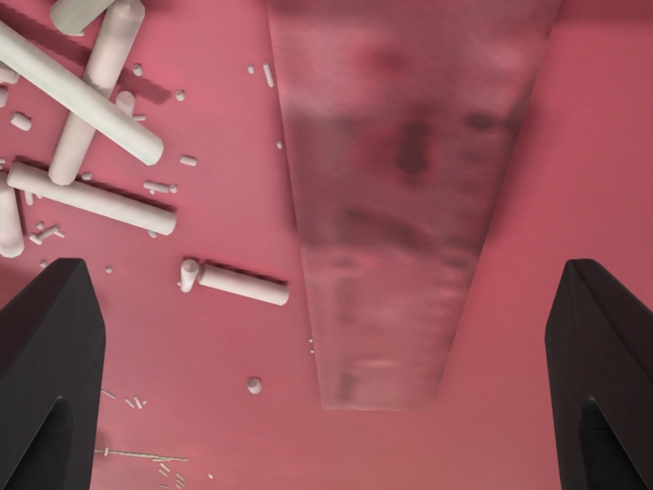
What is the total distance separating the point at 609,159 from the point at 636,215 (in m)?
0.02

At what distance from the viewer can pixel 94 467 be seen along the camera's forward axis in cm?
35.9

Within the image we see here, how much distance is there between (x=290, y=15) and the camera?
0.371 ft

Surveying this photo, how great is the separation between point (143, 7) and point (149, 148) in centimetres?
2.3

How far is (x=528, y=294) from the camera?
194mm

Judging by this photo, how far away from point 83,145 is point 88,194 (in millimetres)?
19

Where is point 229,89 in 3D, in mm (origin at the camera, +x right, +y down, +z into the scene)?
(-16, -25, 131)

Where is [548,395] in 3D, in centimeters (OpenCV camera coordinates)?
(7.1, 4.8, 25.7)

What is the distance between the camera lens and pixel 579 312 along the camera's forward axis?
8.4cm

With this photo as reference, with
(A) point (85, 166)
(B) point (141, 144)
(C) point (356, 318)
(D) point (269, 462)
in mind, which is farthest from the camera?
(D) point (269, 462)

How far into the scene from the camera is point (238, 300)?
7.96 inches

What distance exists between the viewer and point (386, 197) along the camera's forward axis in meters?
0.15

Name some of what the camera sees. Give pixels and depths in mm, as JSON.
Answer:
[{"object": "clear red ruler", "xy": [386, 287], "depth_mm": 187}, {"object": "stick offcut", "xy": [6, 223], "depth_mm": 160}]

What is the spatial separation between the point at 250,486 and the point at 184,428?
9.5 cm

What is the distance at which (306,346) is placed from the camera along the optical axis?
227mm

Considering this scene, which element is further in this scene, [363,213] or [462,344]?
[462,344]

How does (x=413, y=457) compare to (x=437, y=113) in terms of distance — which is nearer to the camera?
(x=437, y=113)

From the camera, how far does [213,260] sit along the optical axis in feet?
0.60
